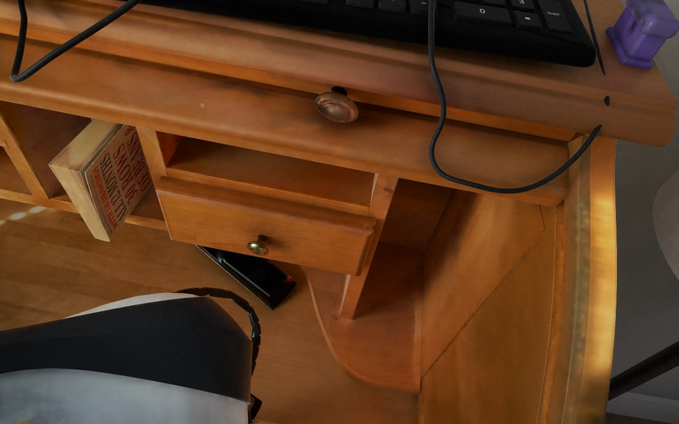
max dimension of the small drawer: 20.5 centimetres
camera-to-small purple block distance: 26.2 centimetres
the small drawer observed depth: 41.4 centimetres
